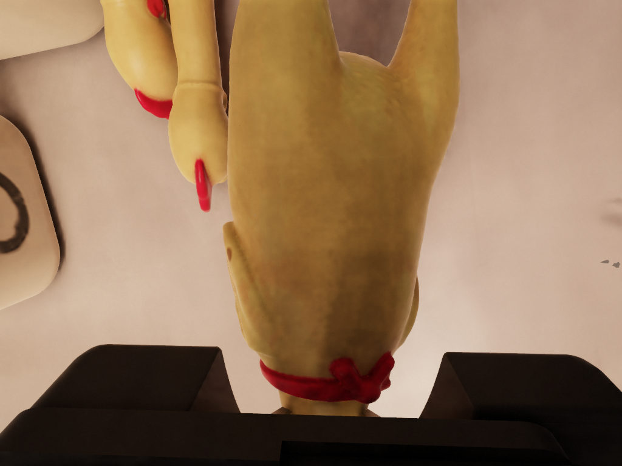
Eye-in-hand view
Q: Find the real distance, not the image one, between the yellow rubber chicken at column 351, row 197 and the spot at pixel column 150, row 220. Measure in centimetres.
A: 21.6 centimetres
Q: What distance separates the yellow rubber chicken at column 351, row 197 from the camera in centimetres?
A: 10.3 centimetres
Q: how far away is the spot at pixel column 167, row 337 from the camera in this shot
Measure in centimetres.
A: 28.5 centimetres
Q: How much distance separates the camera from the spot at pixel column 62, row 298 in centimetres?
A: 30.2 centimetres
Q: What depth would a depth sensor at the camera report for the spot at pixel column 90, row 317 in centimetres?
A: 29.8 centimetres
